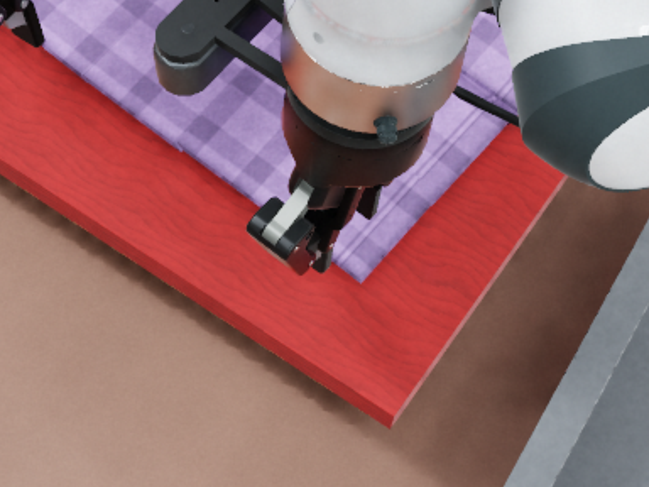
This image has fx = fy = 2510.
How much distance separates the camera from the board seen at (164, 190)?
1.41 metres.

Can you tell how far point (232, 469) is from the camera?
Roughly 1.43 metres.

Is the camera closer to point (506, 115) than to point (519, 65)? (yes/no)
No

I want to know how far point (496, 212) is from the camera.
Close to 1.43 metres.

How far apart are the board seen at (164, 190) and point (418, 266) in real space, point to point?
Best guess: 0.15 metres.

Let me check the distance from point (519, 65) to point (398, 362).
My estimate is 0.33 metres.

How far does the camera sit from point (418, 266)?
Roughly 1.41 metres.

